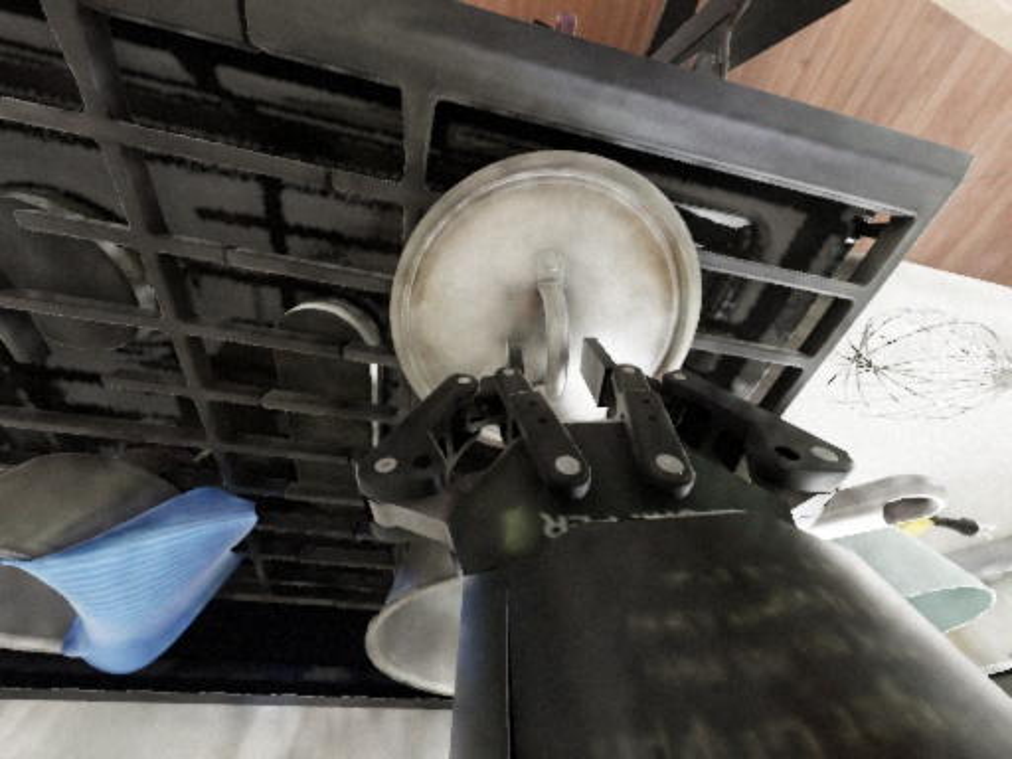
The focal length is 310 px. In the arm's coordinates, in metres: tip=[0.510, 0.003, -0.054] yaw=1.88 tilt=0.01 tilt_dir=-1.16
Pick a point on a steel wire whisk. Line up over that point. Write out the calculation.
Steel wire whisk: at (1001, 382)
Spot straight below the gripper: (545, 341)
Gap right in the image: about 0.378 m
Gap up in the image: about -0.052 m
Image right, in the arm's axes = (cos(yaw), sin(yaw)) = (cos(1.88), sin(1.88)) = (-0.304, 0.953)
Image up, in the arm's axes = (-sin(yaw), cos(yaw)) = (-0.953, -0.304)
Move = gap right * image right + gap up * image up = 0.378 * (-0.304, 0.953) + (-0.052) * (-0.953, -0.304) = (-0.065, 0.376) m
Goal = tip + move = (0.510, 0.003) + (-0.065, 0.376) = (0.445, 0.379) m
Length of the move = sqrt((-0.065)^2 + 0.376^2) = 0.382 m
Lined up before moving (within 0.02 m)? 0.382 >= 0.02, so no
